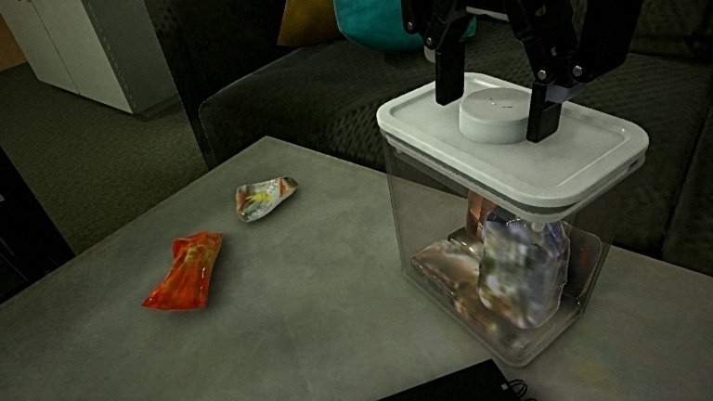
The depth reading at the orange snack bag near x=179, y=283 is 0.41 meters.
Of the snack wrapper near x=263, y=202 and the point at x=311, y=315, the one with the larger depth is the snack wrapper near x=263, y=202.
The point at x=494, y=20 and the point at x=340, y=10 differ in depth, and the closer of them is the point at x=340, y=10.
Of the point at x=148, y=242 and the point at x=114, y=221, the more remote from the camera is the point at x=114, y=221.
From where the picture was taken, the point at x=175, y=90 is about 1.91 meters away.
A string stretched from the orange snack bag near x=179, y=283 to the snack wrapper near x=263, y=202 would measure 0.13 meters.
